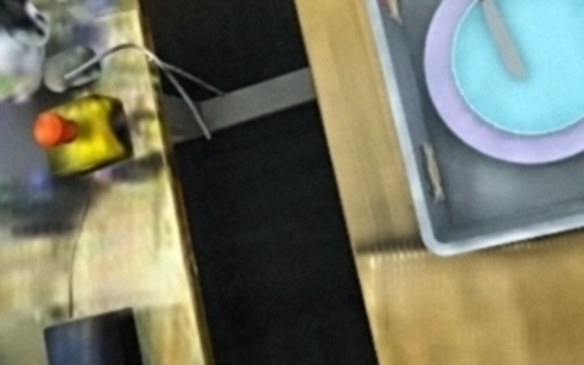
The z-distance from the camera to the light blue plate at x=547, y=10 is 67.6 centimeters.
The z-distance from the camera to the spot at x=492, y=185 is 70.7 centimeters.
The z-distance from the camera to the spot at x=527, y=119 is 68.4 centimeters.
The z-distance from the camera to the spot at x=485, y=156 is 71.0 centimeters.
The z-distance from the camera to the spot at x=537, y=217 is 62.5 centimeters.
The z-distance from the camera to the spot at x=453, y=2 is 70.8 centimeters.
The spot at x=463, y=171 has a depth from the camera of 72.0 centimeters.
